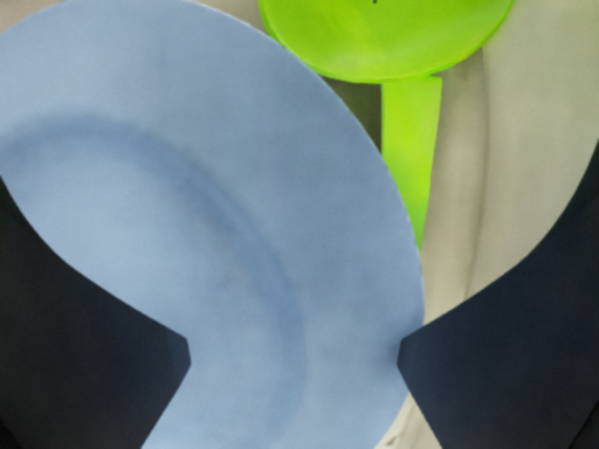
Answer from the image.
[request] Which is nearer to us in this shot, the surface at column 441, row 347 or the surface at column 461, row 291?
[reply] Comparing the surface at column 441, row 347 and the surface at column 461, row 291, the smaller distance from the camera belongs to the surface at column 441, row 347.
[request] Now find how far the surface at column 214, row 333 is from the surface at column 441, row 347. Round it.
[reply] A string stretched from the surface at column 441, row 347 to the surface at column 214, row 333 would measure 9 cm.
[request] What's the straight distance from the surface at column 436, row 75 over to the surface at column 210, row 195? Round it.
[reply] The vector from the surface at column 436, row 75 to the surface at column 210, row 195 has a length of 11 cm.
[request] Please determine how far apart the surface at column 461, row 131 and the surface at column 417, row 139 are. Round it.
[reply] The segment joining the surface at column 461, row 131 and the surface at column 417, row 139 has a length of 4 cm.
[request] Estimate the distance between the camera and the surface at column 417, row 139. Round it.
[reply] From the lens, the surface at column 417, row 139 is about 10 cm away.
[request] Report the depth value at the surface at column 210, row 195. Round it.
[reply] The surface at column 210, row 195 is at a depth of 9 cm.
